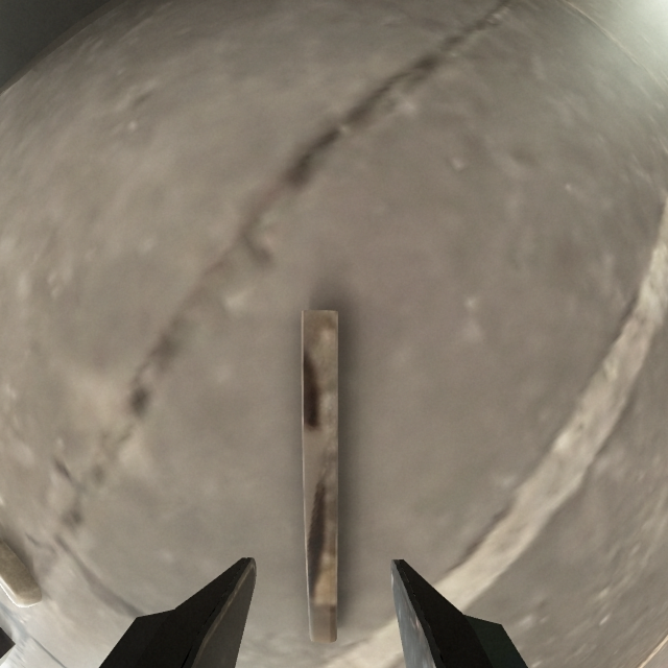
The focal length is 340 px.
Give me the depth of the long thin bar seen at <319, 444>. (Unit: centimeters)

9.7 cm

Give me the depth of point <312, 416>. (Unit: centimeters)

9.7 cm

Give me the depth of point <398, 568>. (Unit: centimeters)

6.0 cm

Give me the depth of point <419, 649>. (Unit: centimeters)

3.6 cm

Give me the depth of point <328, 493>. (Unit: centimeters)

9.6 cm

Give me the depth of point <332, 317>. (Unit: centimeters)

9.9 cm

